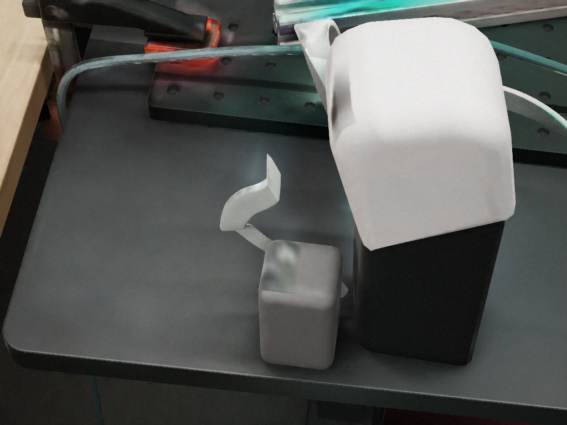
In camera coordinates, the spot at (511, 153) has a depth of 50cm.
Comparing the white rounded box near (407, 138) and the spot at (1, 243), the more distant object is the spot at (1, 243).
The depth of the small grey block near (295, 299) is 59cm.
The distance between the lens and the spot at (57, 277) is 67cm.
The z-distance from the camera to the spot at (545, 260) is 68cm.
The distance of the spot at (545, 260) from the small grey block near (295, 299) is about 16cm.
